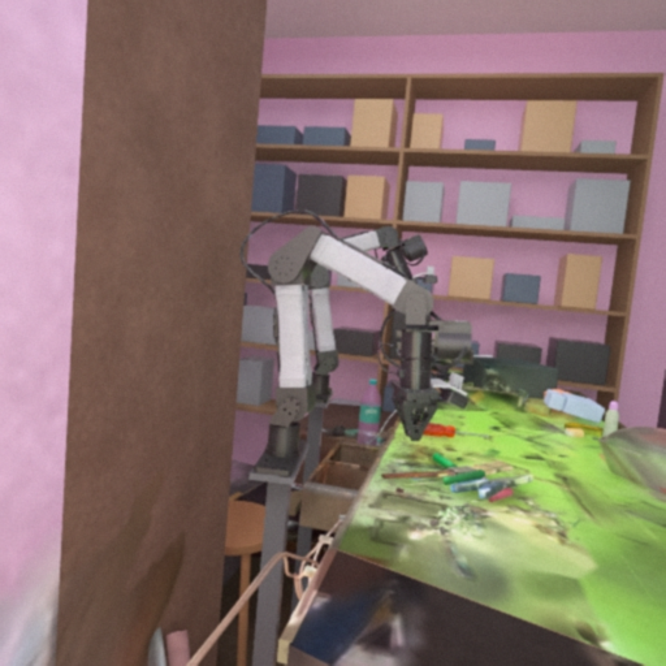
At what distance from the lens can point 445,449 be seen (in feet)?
3.97

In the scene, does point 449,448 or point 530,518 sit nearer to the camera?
point 530,518

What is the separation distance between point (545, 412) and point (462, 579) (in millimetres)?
1162

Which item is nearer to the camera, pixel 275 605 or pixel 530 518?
pixel 530 518

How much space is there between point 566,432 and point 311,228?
38.61 inches

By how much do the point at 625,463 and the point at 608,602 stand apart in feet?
1.82

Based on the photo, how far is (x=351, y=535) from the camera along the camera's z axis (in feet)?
2.44

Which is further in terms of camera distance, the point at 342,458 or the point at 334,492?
the point at 342,458

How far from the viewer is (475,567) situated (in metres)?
0.69

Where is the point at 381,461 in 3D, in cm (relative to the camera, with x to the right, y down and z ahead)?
(10.2, 26.7, 108.3)

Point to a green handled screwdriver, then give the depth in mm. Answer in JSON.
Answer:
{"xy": [459, 478], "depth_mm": 960}

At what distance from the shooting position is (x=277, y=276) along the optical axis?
3.171 ft

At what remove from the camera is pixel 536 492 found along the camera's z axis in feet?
3.23

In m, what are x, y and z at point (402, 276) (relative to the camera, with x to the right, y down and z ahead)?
(0.131, -0.107, 0.982)

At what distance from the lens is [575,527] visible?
84.1 cm

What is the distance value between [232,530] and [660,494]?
42.08 inches

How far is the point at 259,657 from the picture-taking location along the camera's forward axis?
1052 millimetres

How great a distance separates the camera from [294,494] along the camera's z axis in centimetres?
124.2
